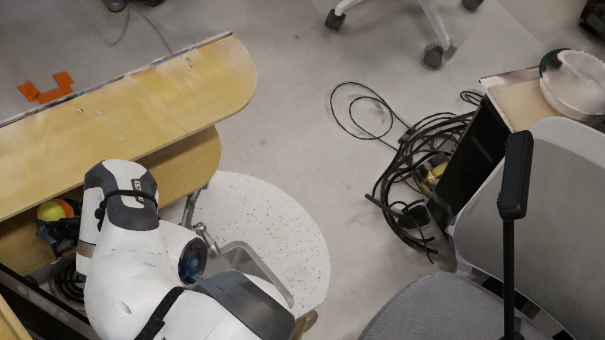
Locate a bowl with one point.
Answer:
(565, 79)

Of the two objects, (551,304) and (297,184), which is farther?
(297,184)

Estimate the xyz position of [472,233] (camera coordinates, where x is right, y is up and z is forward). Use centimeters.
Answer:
(35.9, -13.4, 212.3)

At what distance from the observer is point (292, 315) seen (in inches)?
40.58

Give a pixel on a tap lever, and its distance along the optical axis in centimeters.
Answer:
(200,230), 196.8 centimeters

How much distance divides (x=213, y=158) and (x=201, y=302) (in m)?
0.833

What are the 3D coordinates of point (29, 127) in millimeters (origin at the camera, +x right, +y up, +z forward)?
(-427, 66, 1559)

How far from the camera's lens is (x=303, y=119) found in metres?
3.071

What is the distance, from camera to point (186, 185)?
1.780 meters

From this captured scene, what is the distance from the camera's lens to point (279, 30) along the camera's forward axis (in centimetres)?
330.2

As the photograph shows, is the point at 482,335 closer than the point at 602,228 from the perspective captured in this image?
No

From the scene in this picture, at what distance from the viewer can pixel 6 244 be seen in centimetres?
162.2

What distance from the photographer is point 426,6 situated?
10.949ft

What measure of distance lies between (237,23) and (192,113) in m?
1.669

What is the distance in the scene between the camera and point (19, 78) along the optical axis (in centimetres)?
291.7

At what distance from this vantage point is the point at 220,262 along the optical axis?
2.017 m

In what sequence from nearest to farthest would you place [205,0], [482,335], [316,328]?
[482,335]
[316,328]
[205,0]

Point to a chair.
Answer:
(432,60)

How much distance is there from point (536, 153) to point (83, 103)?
916mm

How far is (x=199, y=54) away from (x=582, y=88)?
4.071ft
